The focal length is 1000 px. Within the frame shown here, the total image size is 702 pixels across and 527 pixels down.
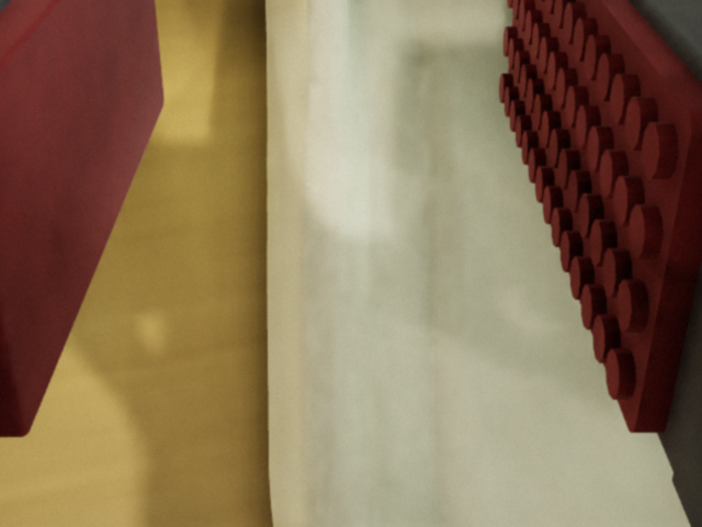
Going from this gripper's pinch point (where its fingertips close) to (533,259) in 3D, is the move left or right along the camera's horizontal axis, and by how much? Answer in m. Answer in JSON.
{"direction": "right", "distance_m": 0.027}

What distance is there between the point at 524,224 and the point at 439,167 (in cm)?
1.4

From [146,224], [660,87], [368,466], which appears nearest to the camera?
[660,87]

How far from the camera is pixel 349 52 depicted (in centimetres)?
13.3

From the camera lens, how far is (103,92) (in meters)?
0.081

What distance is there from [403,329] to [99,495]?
0.054 meters

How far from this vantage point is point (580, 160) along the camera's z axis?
0.247 ft

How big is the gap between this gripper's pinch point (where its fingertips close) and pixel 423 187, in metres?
0.039

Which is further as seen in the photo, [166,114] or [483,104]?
[166,114]

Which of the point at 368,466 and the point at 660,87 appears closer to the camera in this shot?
the point at 660,87

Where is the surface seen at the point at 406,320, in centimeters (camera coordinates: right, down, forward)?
(0.7, 0.8, 13.3)

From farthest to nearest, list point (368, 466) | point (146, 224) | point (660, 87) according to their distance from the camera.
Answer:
point (146, 224) > point (368, 466) > point (660, 87)

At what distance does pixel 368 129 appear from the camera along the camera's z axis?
13.5 centimetres

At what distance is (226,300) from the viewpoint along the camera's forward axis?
0.155m

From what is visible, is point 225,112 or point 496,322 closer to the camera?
point 496,322

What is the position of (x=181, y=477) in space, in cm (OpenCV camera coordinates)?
(-2.5, 3.2, 15.1)

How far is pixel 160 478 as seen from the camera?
0.151m

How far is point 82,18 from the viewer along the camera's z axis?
2.94 inches

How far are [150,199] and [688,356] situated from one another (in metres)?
0.114

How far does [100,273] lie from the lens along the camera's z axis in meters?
0.156

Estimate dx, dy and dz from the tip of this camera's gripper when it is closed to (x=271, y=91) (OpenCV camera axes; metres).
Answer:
(-0.010, 0.000, 0.046)

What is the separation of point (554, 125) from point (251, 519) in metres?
0.090

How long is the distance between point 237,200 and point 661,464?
2.93 inches

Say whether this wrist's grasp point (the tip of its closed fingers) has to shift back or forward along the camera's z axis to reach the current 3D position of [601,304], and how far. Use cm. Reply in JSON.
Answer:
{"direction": "back", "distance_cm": 3.5}

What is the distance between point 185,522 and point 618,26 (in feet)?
0.357

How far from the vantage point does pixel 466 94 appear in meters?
0.138

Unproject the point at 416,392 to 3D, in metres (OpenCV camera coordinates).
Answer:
(0.009, 0.017, 0.131)
